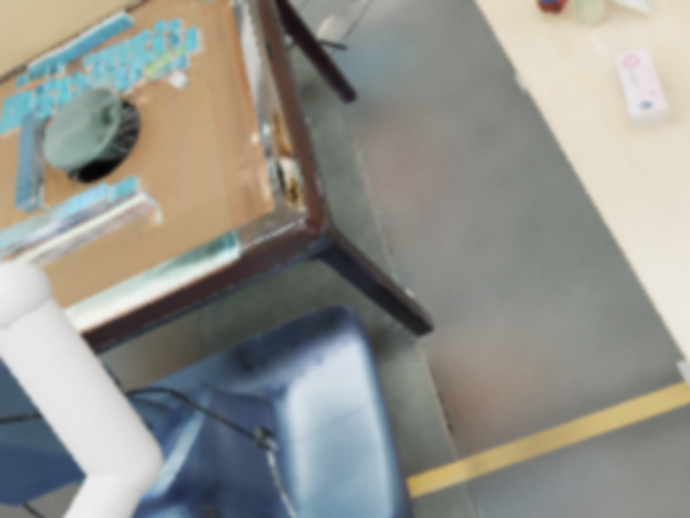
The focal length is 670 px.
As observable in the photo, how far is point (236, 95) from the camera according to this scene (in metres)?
1.528

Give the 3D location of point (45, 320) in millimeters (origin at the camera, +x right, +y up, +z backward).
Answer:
(-346, -60, -827)

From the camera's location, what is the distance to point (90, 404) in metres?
0.838

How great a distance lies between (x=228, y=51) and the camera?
5.240 ft

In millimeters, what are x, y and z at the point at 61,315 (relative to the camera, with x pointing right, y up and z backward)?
(-338, -56, -850)

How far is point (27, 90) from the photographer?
74.32 inches

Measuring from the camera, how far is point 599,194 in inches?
43.82

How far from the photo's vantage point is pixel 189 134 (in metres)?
1.544

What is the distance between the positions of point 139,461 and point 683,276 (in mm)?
800

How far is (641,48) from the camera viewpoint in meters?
1.167

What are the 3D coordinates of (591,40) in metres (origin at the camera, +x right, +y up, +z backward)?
(0.479, 0.427, -1.216)

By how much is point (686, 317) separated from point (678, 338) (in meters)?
0.034

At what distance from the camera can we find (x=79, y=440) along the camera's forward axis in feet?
2.752

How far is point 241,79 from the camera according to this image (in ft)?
5.052
